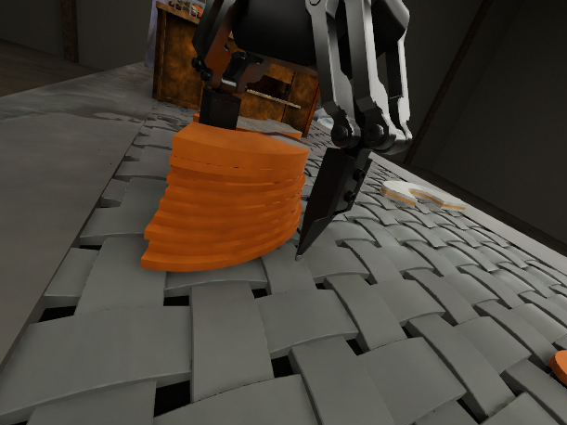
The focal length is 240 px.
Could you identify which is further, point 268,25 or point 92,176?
point 92,176

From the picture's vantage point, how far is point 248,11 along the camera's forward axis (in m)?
0.11

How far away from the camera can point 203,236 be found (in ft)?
0.37

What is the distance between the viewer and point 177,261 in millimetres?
107

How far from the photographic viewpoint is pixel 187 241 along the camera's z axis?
0.11 m

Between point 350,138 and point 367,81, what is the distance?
19mm

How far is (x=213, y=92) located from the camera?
143mm

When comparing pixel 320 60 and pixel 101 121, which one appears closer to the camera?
pixel 320 60

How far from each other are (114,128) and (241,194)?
18.1cm

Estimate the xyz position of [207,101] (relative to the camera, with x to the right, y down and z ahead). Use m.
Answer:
(-0.043, -0.067, 0.148)

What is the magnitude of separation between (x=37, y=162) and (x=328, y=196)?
169 mm

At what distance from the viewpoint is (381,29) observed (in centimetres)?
7.7

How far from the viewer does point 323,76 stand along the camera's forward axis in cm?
7.8

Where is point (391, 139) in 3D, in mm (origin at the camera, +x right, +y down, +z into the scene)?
(36, -24, 73)

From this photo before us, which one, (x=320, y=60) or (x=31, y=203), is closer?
(x=320, y=60)

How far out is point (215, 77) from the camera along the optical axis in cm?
14.0

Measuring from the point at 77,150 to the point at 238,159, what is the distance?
0.13 meters

